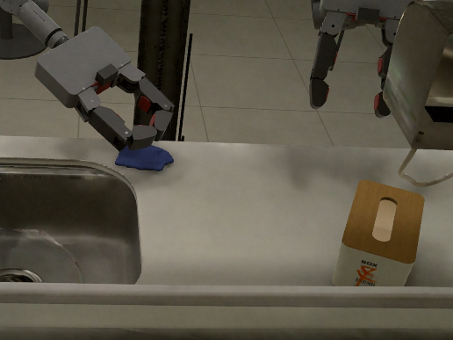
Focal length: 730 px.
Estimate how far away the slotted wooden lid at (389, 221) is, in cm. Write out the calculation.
Physical size ≈ 12.3 cm
Edge pixels: (350, 210), (419, 230)
Size in the image = √((419 − 350)² + (230 − 210)²) = 72 px
Depth = focal length × physical size / size in the image = 730 × 12.3 / 72 = 124.7 cm
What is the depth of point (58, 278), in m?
1.499
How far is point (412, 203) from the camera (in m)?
1.353
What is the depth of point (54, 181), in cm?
154.4
